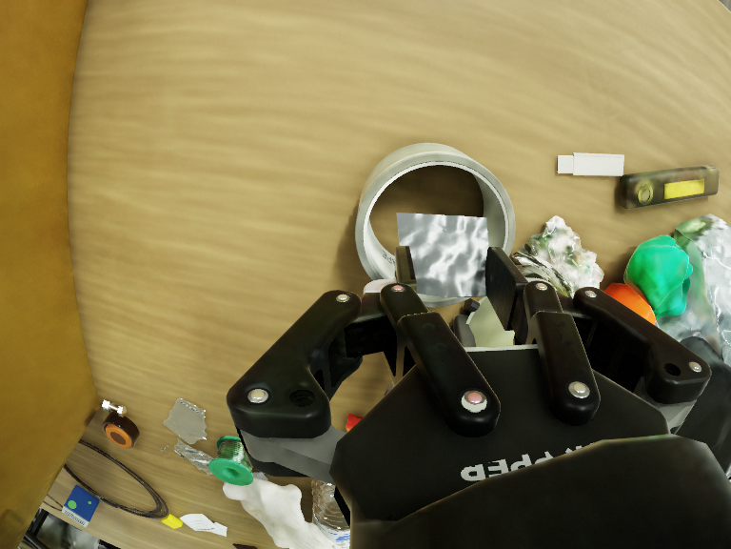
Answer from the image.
**depth from camera for the white cloth at 290,525**
0.316 m

**The green spool at 230,451 further away than point 187,138? (Y/N)**
Y

**Distance of the white paper tag at 216,528 from the lens?**
0.454 m

**From where this photo was taken, how far away is point 152,540?**
0.549 m

**Point 175,154 and the green spool at 230,451: distance?**
0.282 m

**What's the camera's distance to the green toy at 655,259?**
0.206 m

